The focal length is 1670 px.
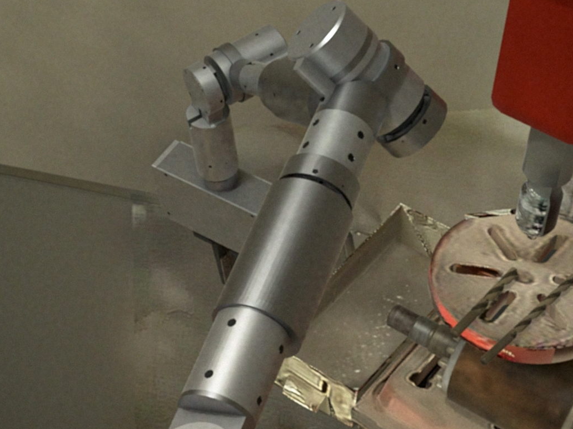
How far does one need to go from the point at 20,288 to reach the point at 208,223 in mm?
1004

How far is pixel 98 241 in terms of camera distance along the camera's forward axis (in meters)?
2.575

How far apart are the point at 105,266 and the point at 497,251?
99.1cm

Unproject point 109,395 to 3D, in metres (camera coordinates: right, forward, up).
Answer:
(-0.304, 2.868, -0.311)

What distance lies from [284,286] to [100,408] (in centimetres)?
180.2

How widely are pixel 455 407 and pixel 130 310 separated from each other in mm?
957

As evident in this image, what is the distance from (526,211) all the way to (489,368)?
0.644ft

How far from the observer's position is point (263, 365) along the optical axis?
1.125 m

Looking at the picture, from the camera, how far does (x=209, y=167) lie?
1.682 meters

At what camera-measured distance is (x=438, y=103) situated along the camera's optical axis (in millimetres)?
1296

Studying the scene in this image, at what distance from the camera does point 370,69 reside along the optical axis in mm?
1260

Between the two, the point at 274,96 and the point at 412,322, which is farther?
the point at 412,322

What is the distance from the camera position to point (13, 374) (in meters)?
2.876

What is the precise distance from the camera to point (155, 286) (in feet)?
8.618

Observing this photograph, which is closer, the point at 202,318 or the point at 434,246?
the point at 434,246

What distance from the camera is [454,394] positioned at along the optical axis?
1.784 m

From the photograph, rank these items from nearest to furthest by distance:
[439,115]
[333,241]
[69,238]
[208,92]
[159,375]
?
[333,241], [439,115], [208,92], [69,238], [159,375]

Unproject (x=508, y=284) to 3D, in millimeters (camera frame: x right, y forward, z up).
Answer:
(229, 1728, -73)

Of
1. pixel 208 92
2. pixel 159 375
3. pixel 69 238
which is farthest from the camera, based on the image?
pixel 159 375

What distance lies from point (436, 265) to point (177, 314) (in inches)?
38.94

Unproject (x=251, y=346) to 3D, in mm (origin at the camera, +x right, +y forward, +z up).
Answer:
(-24, 1125, -89)

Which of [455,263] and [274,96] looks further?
[455,263]

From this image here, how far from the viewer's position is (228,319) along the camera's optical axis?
3.736 ft
